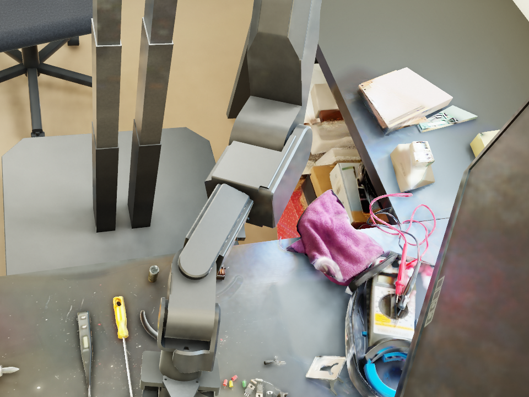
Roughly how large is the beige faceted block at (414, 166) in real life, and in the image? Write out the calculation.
True span ≈ 9.0 cm
Opposite edges: (406, 143), (421, 186)
Span in pixels = √((421 − 406)² + (186 − 143)²) = 46 px
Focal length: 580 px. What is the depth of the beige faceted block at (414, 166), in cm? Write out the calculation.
Depth = focal length × true span / span in pixels = 580 × 9.0 / 46 = 113.5 cm
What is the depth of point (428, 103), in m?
1.21
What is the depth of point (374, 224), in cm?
104.4
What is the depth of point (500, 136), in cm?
82.2
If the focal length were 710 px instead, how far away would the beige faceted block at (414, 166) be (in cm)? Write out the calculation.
Depth = focal length × true span / span in pixels = 710 × 9.0 / 46 = 138.9 cm
